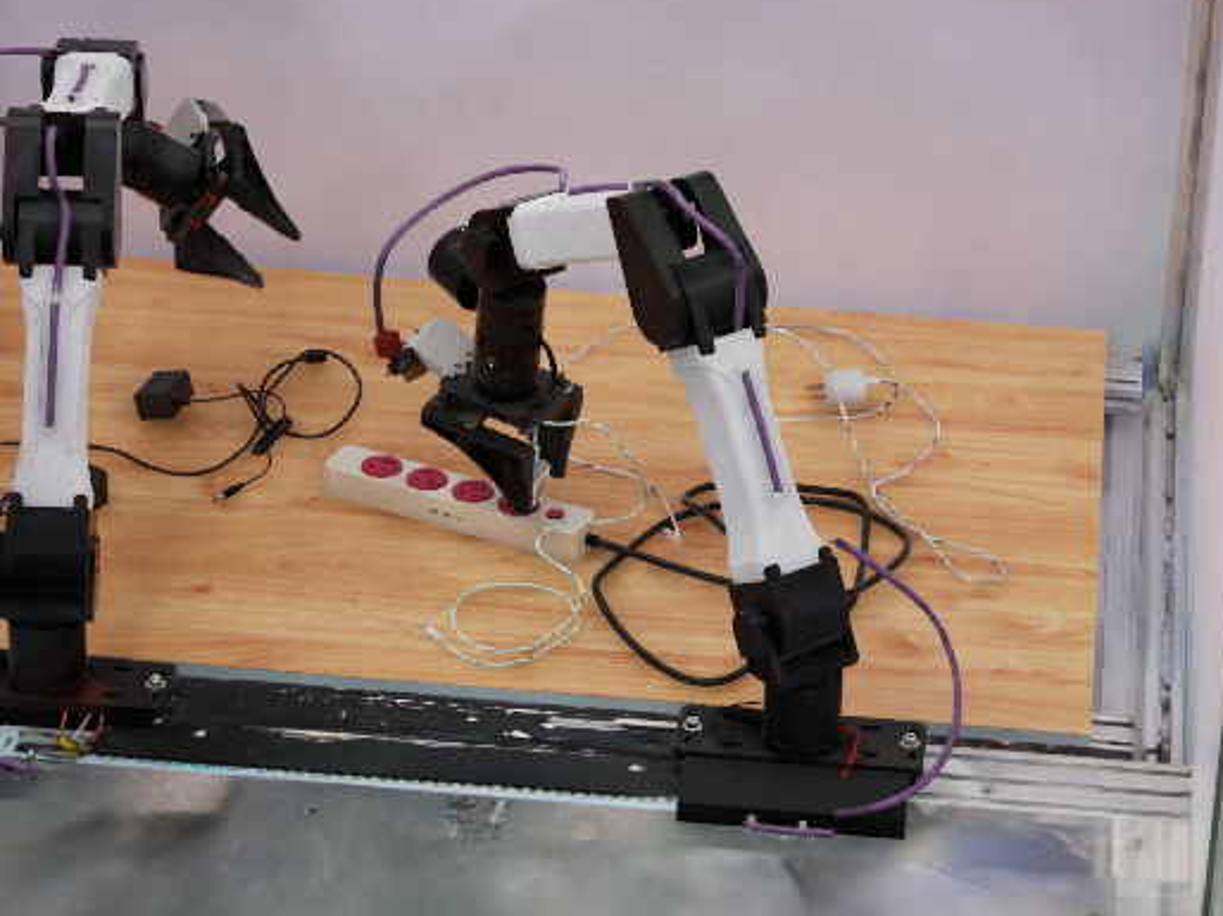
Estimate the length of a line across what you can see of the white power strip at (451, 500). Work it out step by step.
Physical size: about 25.5 cm
Edges: (326, 466), (596, 540)
Apparent size = sqrt((596 - 326)^2 + (540 - 466)^2) = 280 px
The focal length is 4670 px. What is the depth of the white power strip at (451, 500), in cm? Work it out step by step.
Distance = focal length * physical size / apparent size = 4670 * 25.5 / 280 = 425.3 cm
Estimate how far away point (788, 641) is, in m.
3.672
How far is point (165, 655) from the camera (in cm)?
386.0
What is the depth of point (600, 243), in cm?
374.2
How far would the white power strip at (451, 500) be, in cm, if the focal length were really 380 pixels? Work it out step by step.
Distance = focal length * physical size / apparent size = 380 * 25.5 / 280 = 34.6 cm
